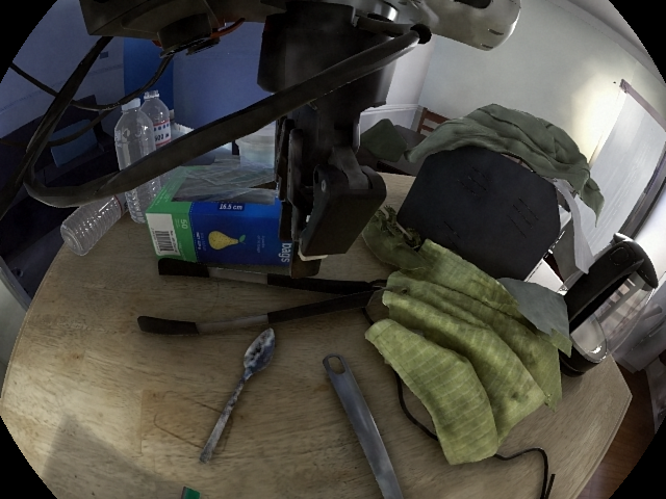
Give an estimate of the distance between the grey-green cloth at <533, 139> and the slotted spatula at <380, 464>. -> 432 millimeters
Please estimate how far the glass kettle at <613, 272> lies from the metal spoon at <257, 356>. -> 410 millimeters
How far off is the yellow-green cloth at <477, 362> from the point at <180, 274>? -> 360 millimeters
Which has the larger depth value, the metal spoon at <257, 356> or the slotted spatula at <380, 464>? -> the metal spoon
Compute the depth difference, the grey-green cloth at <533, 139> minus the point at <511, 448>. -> 91 millimeters
